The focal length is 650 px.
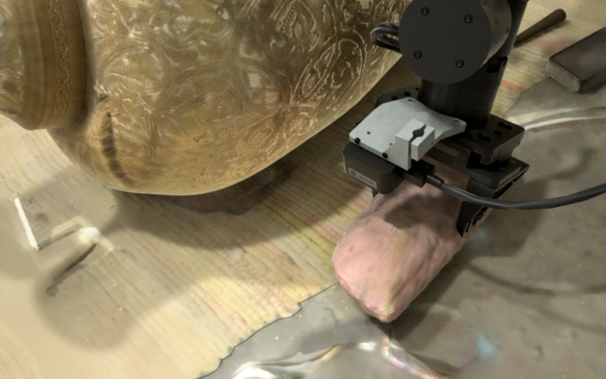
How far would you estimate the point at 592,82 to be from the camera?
2.196 feet

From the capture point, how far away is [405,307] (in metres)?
0.484

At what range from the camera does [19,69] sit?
1.408 feet

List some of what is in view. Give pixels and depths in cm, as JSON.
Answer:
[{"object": "brown handled chisel", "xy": [531, 32], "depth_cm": 73.2}, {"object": "dark sharpening stone", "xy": [583, 57], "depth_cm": 68.1}]

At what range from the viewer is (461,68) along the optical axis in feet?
1.269

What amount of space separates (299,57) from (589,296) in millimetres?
297

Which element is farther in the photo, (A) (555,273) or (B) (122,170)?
(A) (555,273)

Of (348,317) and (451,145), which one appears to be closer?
(451,145)

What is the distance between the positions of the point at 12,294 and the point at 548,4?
672mm

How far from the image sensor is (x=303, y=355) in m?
0.507

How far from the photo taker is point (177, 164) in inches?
18.59

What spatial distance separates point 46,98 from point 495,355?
375 millimetres

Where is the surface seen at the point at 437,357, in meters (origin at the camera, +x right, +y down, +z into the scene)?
(0.103, 0.128, 0.494)

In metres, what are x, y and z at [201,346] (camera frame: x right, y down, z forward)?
(-0.082, 0.126, 0.520)

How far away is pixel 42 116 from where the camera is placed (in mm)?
457

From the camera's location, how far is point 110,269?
58.3 centimetres

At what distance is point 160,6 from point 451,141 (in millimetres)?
223

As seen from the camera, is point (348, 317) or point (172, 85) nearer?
point (172, 85)
